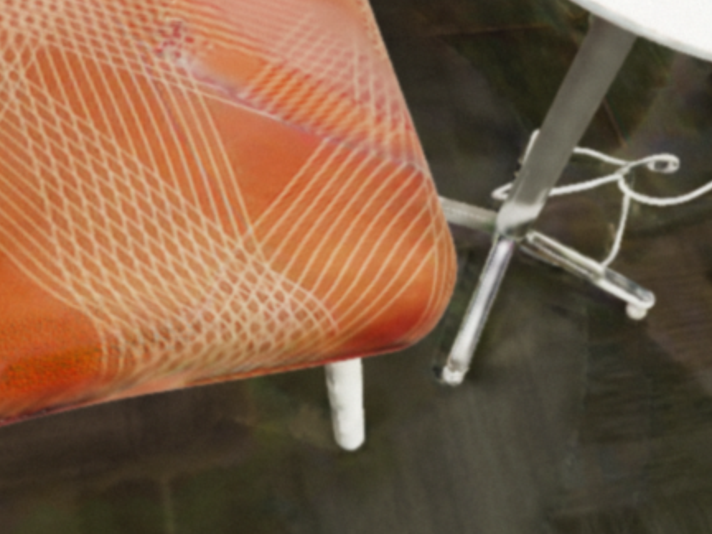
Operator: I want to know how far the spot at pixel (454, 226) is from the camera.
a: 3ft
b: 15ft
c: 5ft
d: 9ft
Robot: c
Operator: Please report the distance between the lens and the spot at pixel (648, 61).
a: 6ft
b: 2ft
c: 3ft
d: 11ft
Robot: a
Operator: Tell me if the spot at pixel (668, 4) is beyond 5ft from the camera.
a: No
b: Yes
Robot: a
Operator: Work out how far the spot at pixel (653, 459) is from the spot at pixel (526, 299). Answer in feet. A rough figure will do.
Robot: 1ft.
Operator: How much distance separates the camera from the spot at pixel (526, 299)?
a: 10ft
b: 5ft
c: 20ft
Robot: b
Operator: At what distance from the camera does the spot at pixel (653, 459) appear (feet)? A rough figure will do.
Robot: 5ft.
